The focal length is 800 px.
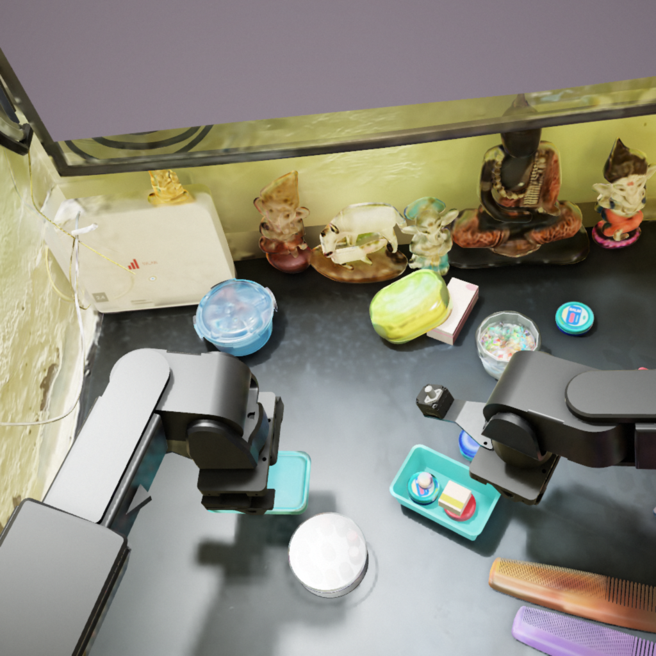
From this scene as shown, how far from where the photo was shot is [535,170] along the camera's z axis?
0.95 metres

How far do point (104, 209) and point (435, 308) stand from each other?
16.42 inches

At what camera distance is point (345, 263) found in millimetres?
1042

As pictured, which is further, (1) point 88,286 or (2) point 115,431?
(1) point 88,286

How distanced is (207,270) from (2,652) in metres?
0.60

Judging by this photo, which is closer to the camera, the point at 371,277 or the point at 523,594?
the point at 523,594

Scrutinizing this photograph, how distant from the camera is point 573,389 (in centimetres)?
61.9

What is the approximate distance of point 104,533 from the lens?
56.3 centimetres

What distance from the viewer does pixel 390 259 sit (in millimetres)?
1062

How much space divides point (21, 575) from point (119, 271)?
0.56 m

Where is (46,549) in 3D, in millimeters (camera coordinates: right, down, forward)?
(-193, 152, 548)

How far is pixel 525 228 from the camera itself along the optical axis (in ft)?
3.31

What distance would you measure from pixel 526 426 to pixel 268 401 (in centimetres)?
25.5

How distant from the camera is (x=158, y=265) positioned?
1026 mm

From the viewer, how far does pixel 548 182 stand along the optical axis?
0.96 meters

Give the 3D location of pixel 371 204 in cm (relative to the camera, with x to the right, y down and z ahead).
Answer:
(5.5, -15.6, 100.9)

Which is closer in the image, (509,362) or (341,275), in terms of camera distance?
(509,362)
